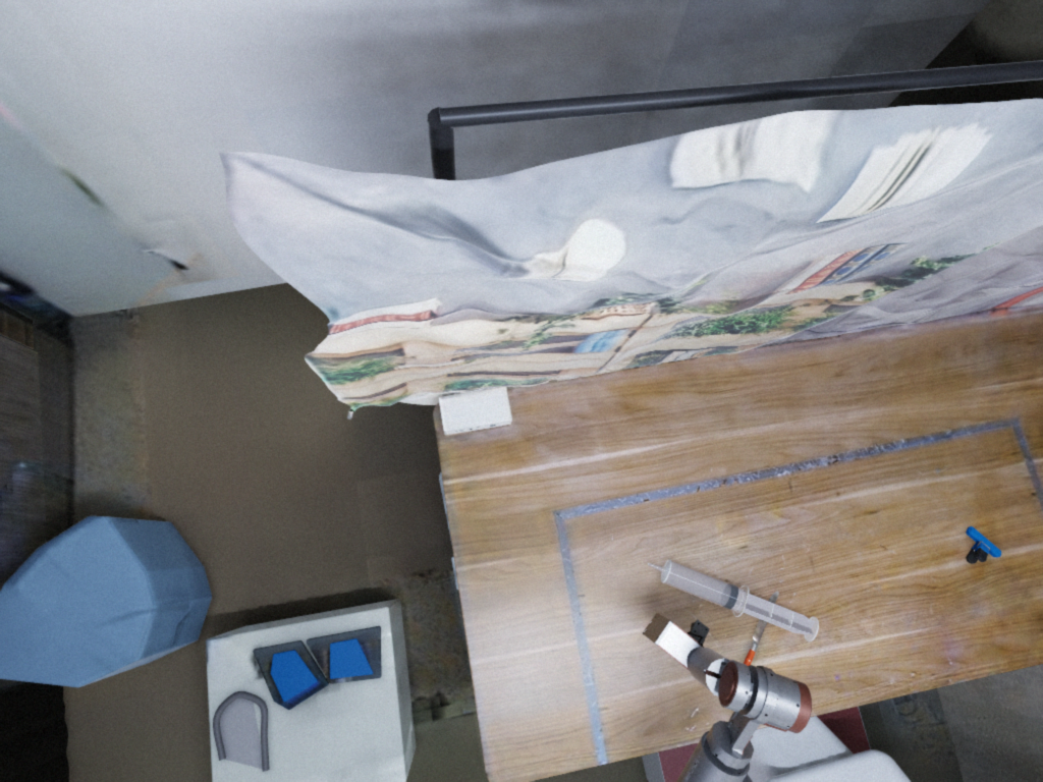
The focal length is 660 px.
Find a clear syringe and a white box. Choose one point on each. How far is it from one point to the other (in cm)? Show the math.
Clear syringe: at (768, 612), depth ≈ 128.0 cm
White box: at (474, 408), depth ≈ 131.6 cm
Offset across the image ≈ 70.1 cm
Depth offset = 131.6 - 128.0 = 3.6 cm
Straight-line distance = √(offset across the image² + depth offset²) = √(70.1² + 3.6²) = 70.2 cm
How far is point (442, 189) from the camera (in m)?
0.559
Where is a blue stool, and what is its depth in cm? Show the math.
Location: (160, 593)
Edges: (105, 516), (105, 677)
Span in the image = 677 - 516 = 161 px
Real span ≈ 39.8 cm
Distance = focal length · real span / span in the image = 660 · 39.8 / 161 = 163.2 cm
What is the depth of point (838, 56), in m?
1.754
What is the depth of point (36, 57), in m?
1.250
